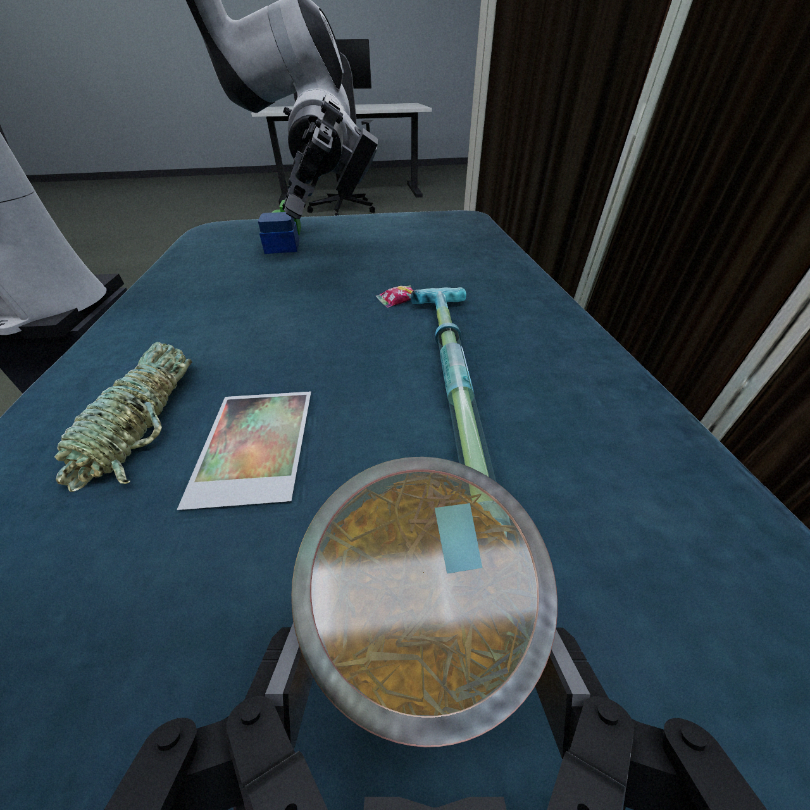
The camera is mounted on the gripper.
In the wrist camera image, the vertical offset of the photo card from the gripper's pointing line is 0.013 m up.
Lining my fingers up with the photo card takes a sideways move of 0.151 m left.
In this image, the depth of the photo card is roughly 0.344 m.
